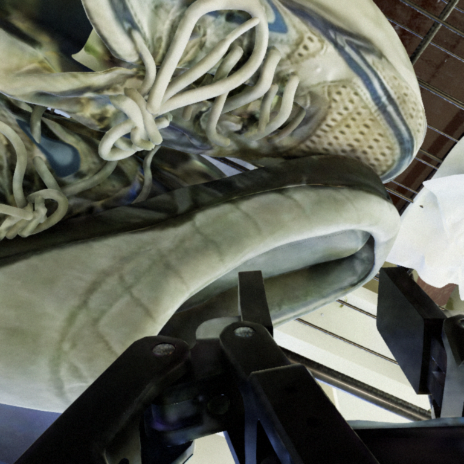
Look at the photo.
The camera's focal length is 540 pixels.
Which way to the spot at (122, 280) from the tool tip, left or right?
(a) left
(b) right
(a) left
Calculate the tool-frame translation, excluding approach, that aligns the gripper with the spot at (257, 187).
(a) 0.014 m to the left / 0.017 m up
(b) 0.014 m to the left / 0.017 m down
(a) 0.014 m to the left / 0.017 m up
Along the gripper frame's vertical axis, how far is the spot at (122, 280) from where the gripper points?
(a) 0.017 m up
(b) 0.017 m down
(b) 0.017 m down
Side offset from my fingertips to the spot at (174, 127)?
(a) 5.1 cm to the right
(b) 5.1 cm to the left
(b) 5.1 cm to the left
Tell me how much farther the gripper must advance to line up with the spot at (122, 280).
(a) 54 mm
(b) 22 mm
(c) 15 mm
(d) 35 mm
(a) 54 mm
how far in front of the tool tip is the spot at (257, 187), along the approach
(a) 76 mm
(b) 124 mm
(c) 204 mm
(a) 76 mm
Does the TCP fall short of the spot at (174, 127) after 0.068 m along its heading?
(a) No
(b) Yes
(b) Yes
